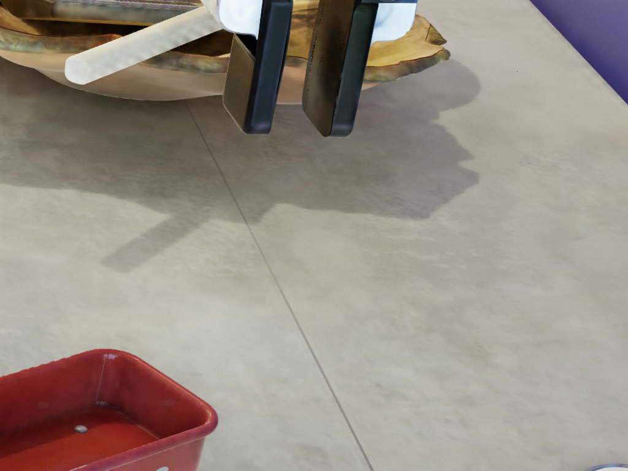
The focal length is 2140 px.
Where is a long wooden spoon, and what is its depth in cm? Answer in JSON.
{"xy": [117, 54], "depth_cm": 76.3}
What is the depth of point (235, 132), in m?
0.888
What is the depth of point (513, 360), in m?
0.748
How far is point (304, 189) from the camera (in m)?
0.848
